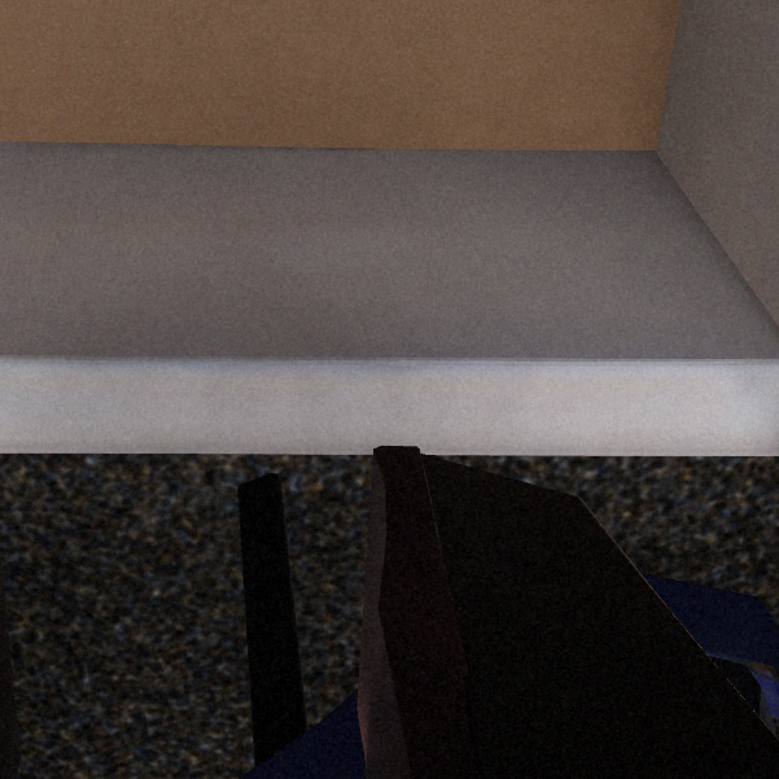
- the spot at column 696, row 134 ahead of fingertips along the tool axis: 134 mm
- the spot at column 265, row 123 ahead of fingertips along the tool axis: 150 mm
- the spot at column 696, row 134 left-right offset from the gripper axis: 70 mm to the right
